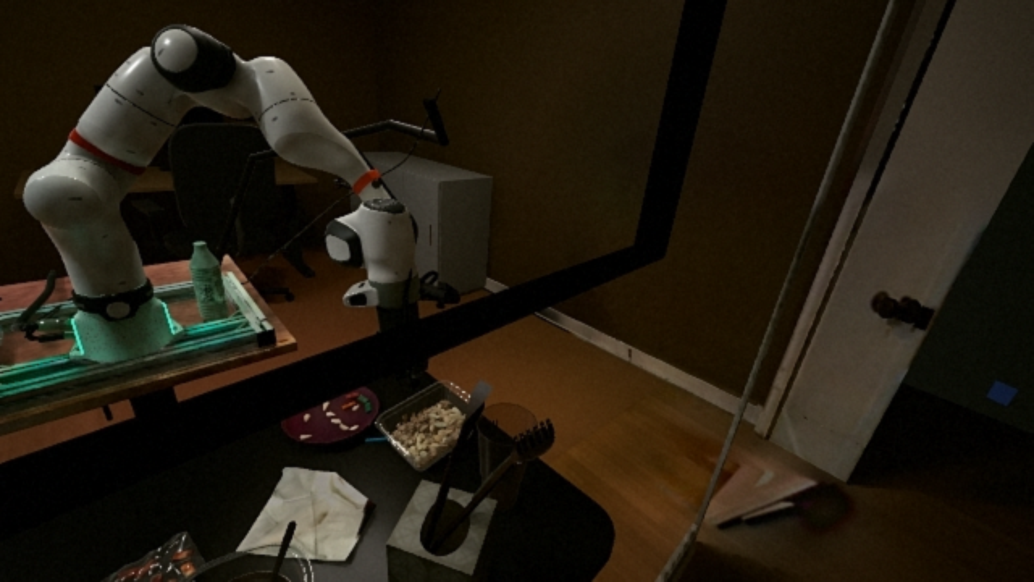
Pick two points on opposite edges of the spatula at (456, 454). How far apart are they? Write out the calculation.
True span ≈ 22.3 cm
Opposite edges: (424, 536), (484, 383)
Span in the image = √((484 - 424)² + (536 - 383)²) = 164 px
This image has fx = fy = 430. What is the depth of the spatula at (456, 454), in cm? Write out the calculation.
Distance = focal length × true span / span in the image = 430 × 22.3 / 164 = 58.5 cm
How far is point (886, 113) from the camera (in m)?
1.462
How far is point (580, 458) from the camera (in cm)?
181.0
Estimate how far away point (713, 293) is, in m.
2.101
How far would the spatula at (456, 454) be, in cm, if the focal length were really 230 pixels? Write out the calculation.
Distance = focal length × true span / span in the image = 230 × 22.3 / 164 = 31.3 cm
